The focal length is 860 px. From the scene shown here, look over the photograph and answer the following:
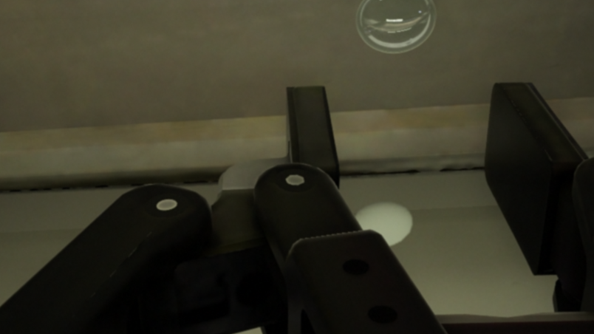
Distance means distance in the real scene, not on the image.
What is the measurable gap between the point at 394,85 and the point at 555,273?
0.302ft

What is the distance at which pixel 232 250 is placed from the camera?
0.121 metres

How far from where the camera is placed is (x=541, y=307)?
203 mm

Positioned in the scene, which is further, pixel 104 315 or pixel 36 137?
pixel 36 137

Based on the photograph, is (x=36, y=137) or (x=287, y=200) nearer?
(x=287, y=200)

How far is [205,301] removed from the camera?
122mm

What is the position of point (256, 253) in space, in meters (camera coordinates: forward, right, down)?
(0.123, -0.006, 0.012)

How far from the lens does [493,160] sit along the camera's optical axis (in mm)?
170

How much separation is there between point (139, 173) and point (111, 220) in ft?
0.373

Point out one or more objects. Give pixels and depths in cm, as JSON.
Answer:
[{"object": "clear round glass", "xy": [415, 16], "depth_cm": 19.6}]

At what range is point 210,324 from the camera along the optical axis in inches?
4.90

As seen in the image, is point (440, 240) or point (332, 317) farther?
point (440, 240)

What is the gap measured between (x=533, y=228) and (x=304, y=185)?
45 mm

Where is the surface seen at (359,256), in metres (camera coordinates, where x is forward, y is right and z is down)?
(0.100, 0.007, 0.011)

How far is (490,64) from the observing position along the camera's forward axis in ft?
0.726

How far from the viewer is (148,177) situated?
0.229m

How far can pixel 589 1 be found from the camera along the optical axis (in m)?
0.206
